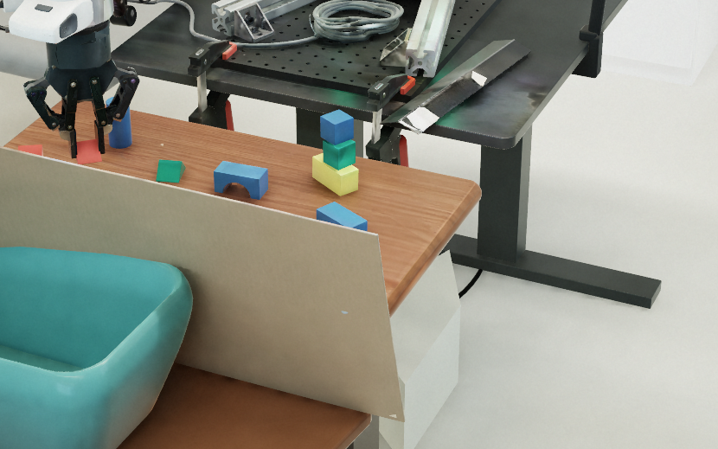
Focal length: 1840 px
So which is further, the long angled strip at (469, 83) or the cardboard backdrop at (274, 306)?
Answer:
The long angled strip.
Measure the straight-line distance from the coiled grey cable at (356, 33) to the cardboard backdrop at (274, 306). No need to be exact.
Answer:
0.6 metres.
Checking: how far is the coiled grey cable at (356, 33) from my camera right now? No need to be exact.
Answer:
2.6 metres.
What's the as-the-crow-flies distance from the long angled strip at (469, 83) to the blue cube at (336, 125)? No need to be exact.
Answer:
0.3 metres.
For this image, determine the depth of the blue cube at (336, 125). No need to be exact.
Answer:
2.2 metres.
